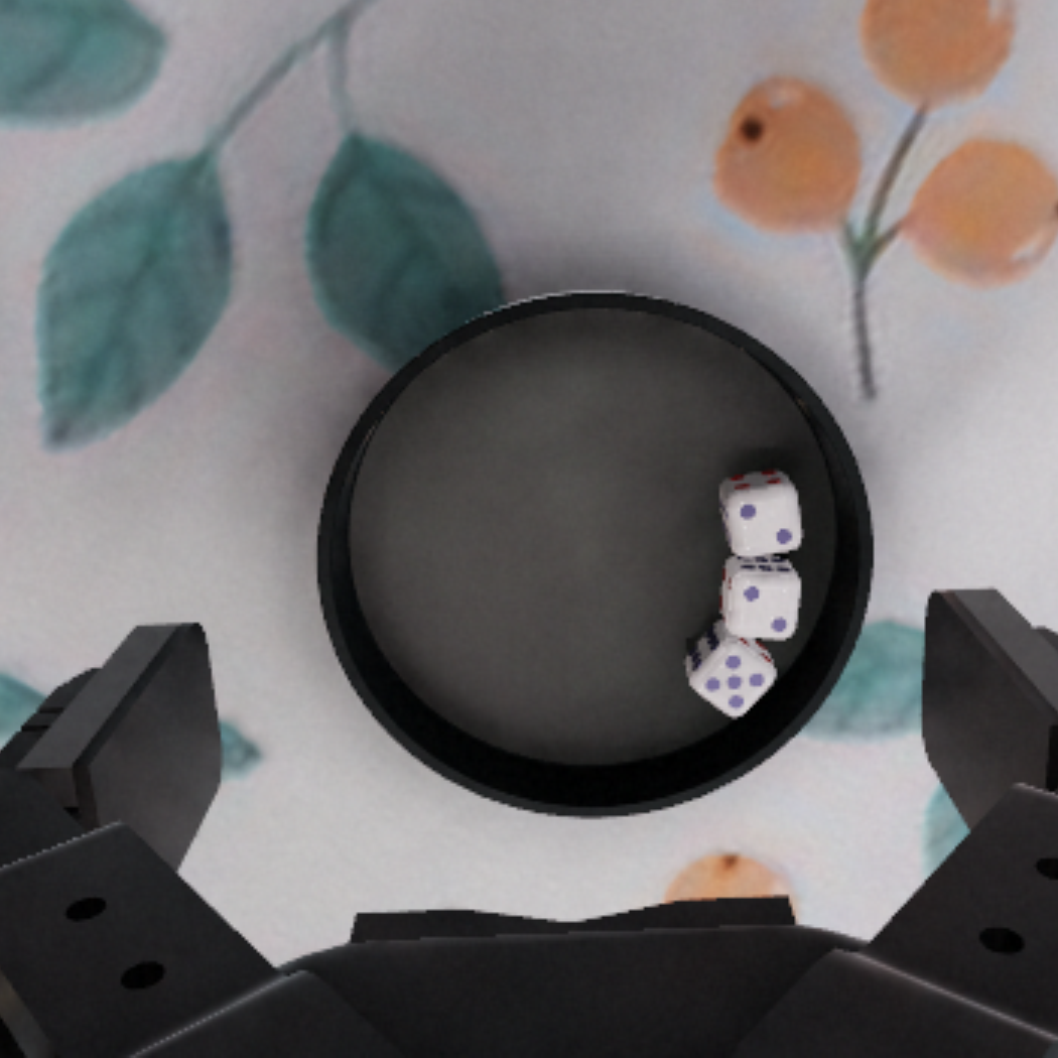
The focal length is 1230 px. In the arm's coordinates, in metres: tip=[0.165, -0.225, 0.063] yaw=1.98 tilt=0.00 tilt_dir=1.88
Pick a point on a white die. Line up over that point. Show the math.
White die: pixel (723, 663)
Going straight down, the gripper lands at: (562, 543)
Offset right in the image: about 0.024 m
Offset up in the image: about -0.017 m
Image right, in the arm's axes = (cos(yaw), sin(yaw)) = (cos(1.98), sin(1.98)) = (-0.398, 0.917)
Image up, in the arm's axes = (-sin(yaw), cos(yaw)) = (-0.917, -0.398)
Move = offset right * image right + offset up * image up = 0.024 * (-0.398, 0.917) + (-0.017) * (-0.917, -0.398) = (0.006, 0.029) m
Goal = tip + move = (0.165, -0.225) + (0.006, 0.029) = (0.171, -0.196) m
Distance to move = sqrt(0.006^2 + 0.029^2) = 0.030 m
Lined up to begin with (within 0.02 m)? 0.030 >= 0.02, so no
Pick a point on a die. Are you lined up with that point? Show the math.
Die: pixel (745, 521)
Going straight down, the gripper lands at: (562, 543)
Offset right in the image: about 0.027 m
Offset up in the image: about 0.006 m
Image right, in the arm's axes = (cos(yaw), sin(yaw)) = (cos(1.98), sin(1.98)) = (-0.398, 0.917)
Image up, in the arm's axes = (-sin(yaw), cos(yaw)) = (-0.917, -0.398)
Move = offset right * image right + offset up * image up = 0.027 * (-0.398, 0.917) + 0.006 * (-0.917, -0.398) = (-0.016, 0.022) m
Goal = tip + move = (0.165, -0.225) + (-0.016, 0.022) = (0.149, -0.203) m
Distance to move = sqrt((-0.016)^2 + 0.022^2) = 0.027 m
Lined up (within 0.02 m)? 0.027 >= 0.02, so no
